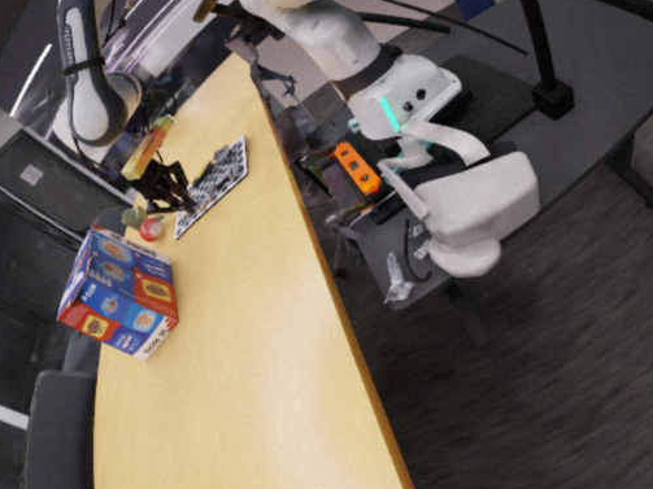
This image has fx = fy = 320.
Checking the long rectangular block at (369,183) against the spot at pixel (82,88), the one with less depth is the spot at pixel (82,88).
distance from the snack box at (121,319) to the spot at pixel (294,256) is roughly 37.9cm
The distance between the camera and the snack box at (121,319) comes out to 53.8cm.
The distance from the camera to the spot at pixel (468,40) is 68.8cm.
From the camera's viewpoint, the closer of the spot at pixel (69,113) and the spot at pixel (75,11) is the spot at pixel (75,11).
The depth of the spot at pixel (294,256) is 50.1cm.
